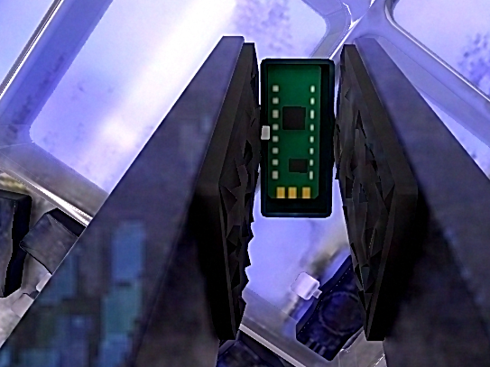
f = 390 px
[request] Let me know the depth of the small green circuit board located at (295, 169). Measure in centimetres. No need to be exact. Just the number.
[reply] 8
